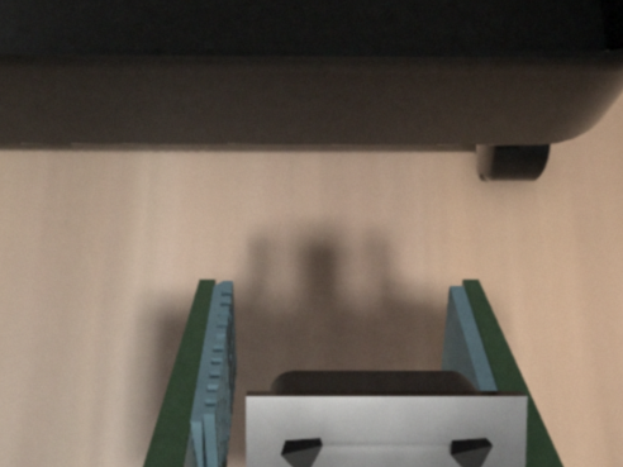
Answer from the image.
### Which has more distance from the camera: point (371, 417) or point (253, 325)?
Point (253, 325) lies farther out.

### How far back from the lens is point (604, 46)?
About 38.3 cm from the camera.

### How far do you reckon point (253, 325) is from point (604, 46)?
Roughly 20.8 cm.

### Which is nearer to us in this shot, point (429, 220) or point (185, 84)?
Looks like point (185, 84).

### Now find how far point (79, 75) is from point (144, 422).
~17.1 cm

### I'd like the distance from the camera to point (144, 422).
Looks like 39.3 cm.

### how far point (429, 220) from point (371, 417)
36.0 cm or so.

### Please tell me the depth of point (79, 75) as seen from the camera.
That's 30.4 cm.

